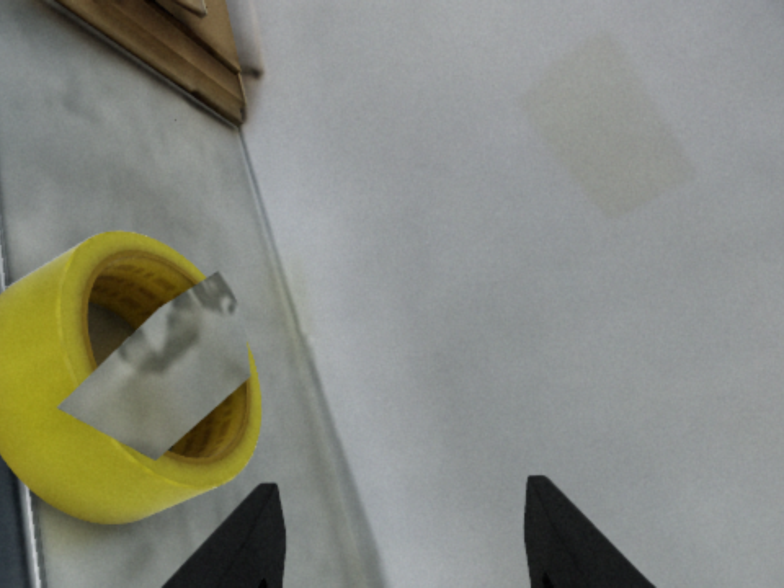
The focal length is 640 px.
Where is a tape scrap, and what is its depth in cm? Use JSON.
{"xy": [129, 409], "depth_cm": 19.1}
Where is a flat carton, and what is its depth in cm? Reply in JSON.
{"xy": [183, 48], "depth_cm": 39.8}
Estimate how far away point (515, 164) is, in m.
0.346
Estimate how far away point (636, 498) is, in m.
0.287
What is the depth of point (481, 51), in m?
0.370
